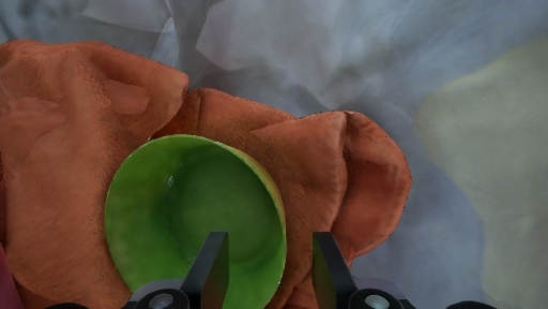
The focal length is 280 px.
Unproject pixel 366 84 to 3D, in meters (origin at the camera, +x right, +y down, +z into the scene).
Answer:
(0.056, -0.043, 0.173)

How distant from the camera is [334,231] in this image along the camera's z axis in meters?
0.168

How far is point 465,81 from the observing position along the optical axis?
5.49 inches

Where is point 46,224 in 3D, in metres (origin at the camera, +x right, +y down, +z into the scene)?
(-0.143, 0.044, 0.178)

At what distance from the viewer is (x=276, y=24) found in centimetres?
23.0

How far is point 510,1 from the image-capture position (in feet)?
0.443

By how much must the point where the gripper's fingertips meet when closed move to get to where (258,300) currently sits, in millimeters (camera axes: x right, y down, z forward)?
(-8, 50, 62)

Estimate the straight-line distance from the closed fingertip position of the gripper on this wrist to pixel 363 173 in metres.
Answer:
0.077

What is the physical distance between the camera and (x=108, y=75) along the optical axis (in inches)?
8.31

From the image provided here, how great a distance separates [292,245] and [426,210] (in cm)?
9.7

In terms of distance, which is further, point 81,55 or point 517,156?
point 81,55

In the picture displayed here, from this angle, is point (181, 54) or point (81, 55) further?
point (181, 54)

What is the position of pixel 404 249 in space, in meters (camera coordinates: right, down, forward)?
(0.100, 0.073, 0.218)

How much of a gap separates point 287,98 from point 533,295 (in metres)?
0.222

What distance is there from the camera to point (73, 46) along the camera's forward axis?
0.210m

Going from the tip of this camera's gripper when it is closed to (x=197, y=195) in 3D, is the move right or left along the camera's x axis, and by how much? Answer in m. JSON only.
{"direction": "left", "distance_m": 0.057}

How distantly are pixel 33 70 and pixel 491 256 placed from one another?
0.320 meters

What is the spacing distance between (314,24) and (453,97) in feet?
0.319

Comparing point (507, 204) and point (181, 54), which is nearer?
point (507, 204)

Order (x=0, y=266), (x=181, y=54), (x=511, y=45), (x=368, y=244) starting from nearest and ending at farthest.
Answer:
(x=511, y=45), (x=368, y=244), (x=0, y=266), (x=181, y=54)

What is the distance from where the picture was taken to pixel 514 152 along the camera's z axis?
0.457 ft

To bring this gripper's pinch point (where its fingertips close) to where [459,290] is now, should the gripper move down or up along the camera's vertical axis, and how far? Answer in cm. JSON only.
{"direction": "down", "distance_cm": 4.4}

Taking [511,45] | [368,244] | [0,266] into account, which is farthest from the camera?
[0,266]

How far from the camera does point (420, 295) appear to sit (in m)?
0.198

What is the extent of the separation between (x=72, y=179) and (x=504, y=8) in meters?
0.261

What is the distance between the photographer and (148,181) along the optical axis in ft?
0.664

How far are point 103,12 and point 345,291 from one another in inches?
14.79
